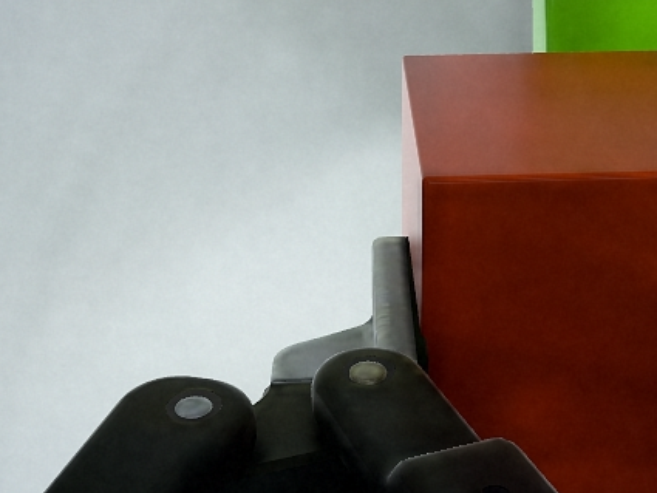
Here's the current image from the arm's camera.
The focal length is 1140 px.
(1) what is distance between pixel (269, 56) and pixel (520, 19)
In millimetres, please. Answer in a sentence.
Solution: Going straight from pixel (269, 56) to pixel (520, 19) covers 64 millimetres.
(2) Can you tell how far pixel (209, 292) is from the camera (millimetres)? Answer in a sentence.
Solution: From the lens, pixel (209, 292) is about 321 millimetres away.
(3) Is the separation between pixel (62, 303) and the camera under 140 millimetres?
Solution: No
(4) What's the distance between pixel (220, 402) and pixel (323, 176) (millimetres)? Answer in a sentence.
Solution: Between pixel (220, 402) and pixel (323, 176), the distance is 192 millimetres.
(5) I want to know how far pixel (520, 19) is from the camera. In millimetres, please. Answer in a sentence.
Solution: Pixel (520, 19) appears at a camera distance of 287 millimetres.
